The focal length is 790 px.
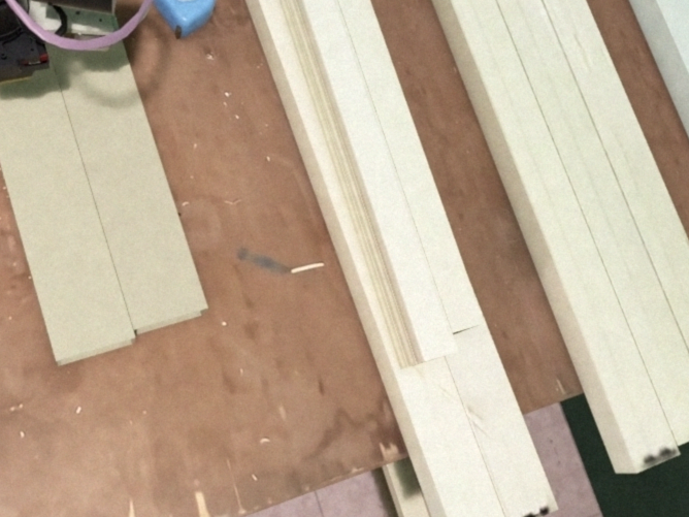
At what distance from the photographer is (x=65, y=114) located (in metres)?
0.779

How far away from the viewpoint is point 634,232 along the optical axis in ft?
3.181

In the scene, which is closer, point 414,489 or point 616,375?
point 616,375

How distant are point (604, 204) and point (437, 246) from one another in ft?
0.908

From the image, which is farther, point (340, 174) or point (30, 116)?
point (340, 174)

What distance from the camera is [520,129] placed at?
95.6 cm

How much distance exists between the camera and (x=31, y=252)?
2.404ft

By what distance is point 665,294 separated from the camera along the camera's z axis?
96.1 centimetres

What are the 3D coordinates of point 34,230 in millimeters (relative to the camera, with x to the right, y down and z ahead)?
(-299, -27, 739)

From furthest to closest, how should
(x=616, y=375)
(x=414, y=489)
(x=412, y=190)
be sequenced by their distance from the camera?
(x=414, y=489) → (x=616, y=375) → (x=412, y=190)

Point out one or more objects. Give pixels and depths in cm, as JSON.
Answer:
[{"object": "cream profile", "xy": [45, 227], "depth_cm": 74.3}]

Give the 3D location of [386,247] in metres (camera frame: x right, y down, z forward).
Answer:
(0.041, -0.011, 0.788)

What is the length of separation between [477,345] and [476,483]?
0.471 ft

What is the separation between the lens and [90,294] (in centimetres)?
74.0

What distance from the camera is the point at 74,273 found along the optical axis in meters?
0.741

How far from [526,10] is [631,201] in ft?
0.898

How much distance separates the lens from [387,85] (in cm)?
83.6

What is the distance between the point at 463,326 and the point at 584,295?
20.7cm
